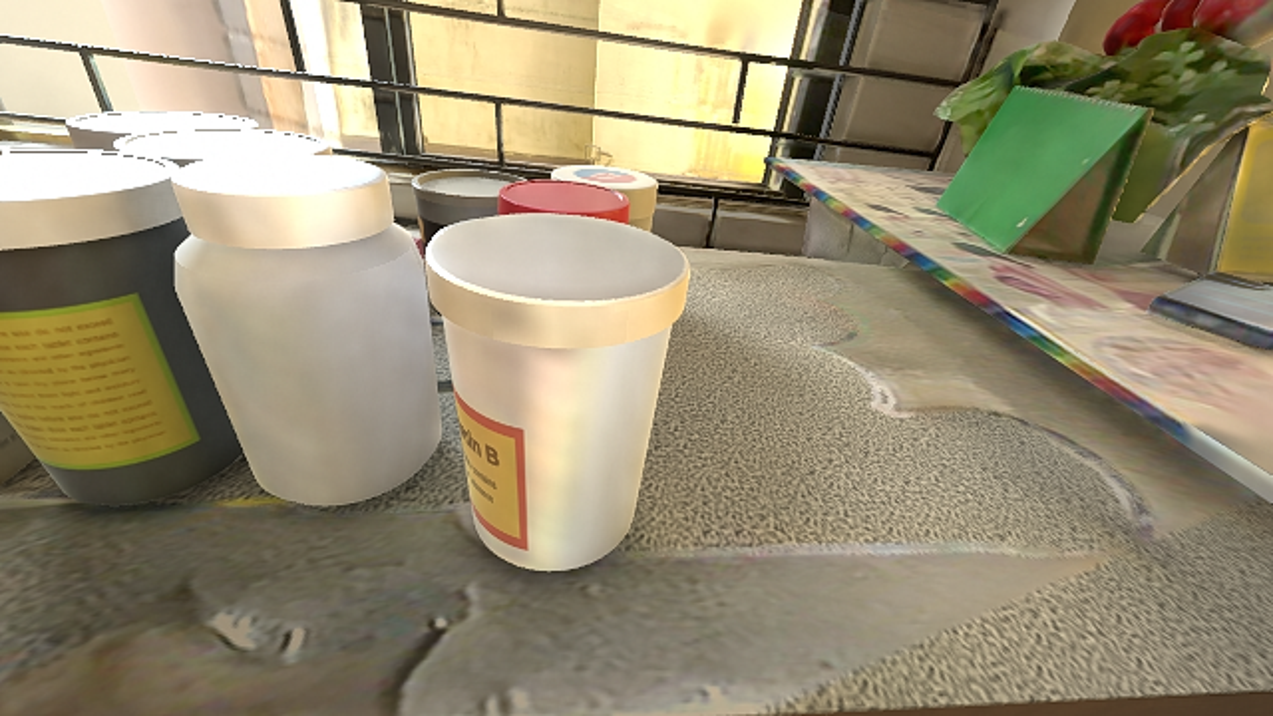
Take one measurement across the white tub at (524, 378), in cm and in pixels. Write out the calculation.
Physical size ≈ 14.5 cm
Edge pixels: (557, 214), (557, 570)
Size in pixels = 570 − 214 = 356 px
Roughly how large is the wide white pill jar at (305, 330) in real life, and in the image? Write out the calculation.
Physical size ≈ 14.7 cm
Edge pixels: (286, 153), (324, 505)
Size in pixels = √((324 − 286)² + (505 − 153)²) = 354 px
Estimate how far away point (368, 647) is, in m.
0.180
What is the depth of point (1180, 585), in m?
0.242
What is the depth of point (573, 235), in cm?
19.0
